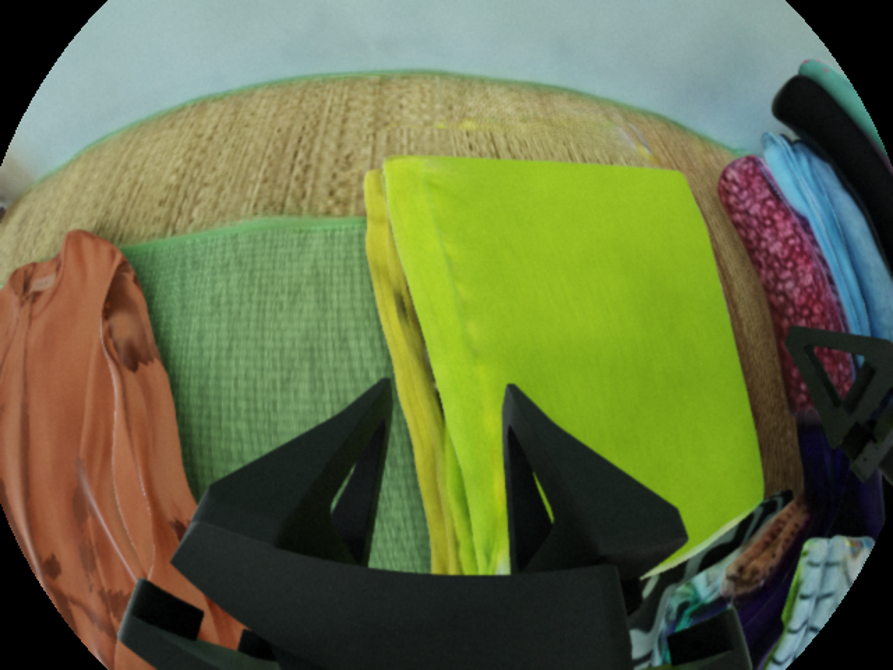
I need to line up with the spot at x=175, y=388. How far sideways, in m? Roughly is fine. Number only. Use signs: + is right.
-0.18
If I'm looking through this camera, how far away is the light blue folded garment at x=786, y=187, in m? Roughly is fine. Number only.
0.18
For this image, determine the depth of the spot at x=88, y=237. I need it in m. Roughly is fine. Number only.
0.17
How far forward must the end effector still travel before its fingertips draw level with the spot at x=349, y=267, in m? Roughly is fine. Number only.
0.11
The spot at x=349, y=267 is on the left or the right of the end effector?
left
How much lateral travel brings the tool tip in line with the light blue folded garment at x=786, y=187, in m? Roughly is fine. Number only. Count right as positive.
0.34
Does reaching the spot at x=88, y=237 mean moving the hand left or right?
left
